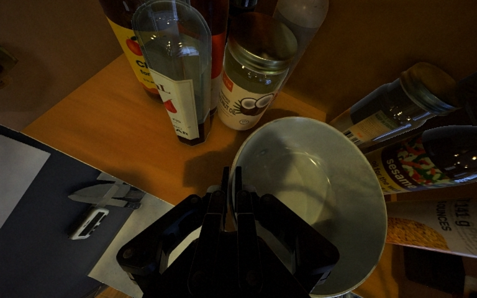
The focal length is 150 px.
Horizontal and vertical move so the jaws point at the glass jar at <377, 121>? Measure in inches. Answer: Right: 7.7 inches, then up: 1.5 inches
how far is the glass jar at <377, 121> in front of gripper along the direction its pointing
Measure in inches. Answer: Approximately 2.5 inches
